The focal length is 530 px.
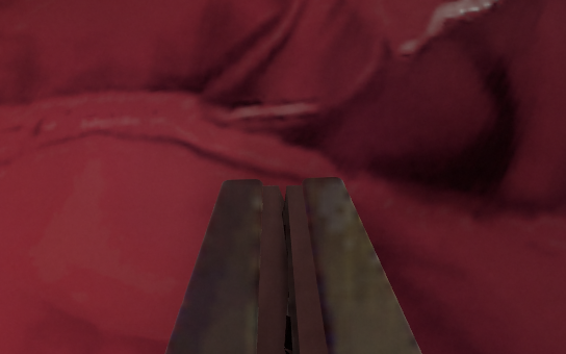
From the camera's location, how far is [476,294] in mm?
94

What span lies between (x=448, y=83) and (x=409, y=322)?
0.045 meters

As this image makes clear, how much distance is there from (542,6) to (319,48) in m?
0.046

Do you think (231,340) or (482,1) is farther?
(482,1)

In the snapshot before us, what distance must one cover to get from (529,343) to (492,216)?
0.076 feet

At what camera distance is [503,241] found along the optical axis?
0.305ft

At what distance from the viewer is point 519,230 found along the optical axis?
0.094m

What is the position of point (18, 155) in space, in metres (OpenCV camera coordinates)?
(-0.051, -0.004, 0.102)

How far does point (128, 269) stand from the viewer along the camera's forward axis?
0.321 ft

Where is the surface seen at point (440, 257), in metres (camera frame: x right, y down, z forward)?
(0.028, 0.014, 0.094)

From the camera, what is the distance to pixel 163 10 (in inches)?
3.98

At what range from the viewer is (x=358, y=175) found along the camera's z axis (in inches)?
3.77

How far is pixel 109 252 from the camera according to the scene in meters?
0.098

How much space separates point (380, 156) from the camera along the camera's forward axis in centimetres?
9.8

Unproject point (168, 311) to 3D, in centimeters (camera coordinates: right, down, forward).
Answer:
(-2.1, 2.5, 9.7)

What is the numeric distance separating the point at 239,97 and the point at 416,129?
34mm

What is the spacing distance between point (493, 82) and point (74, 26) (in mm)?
82

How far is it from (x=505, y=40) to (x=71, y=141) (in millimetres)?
86

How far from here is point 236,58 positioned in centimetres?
10.2

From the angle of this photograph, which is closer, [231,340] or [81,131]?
[231,340]
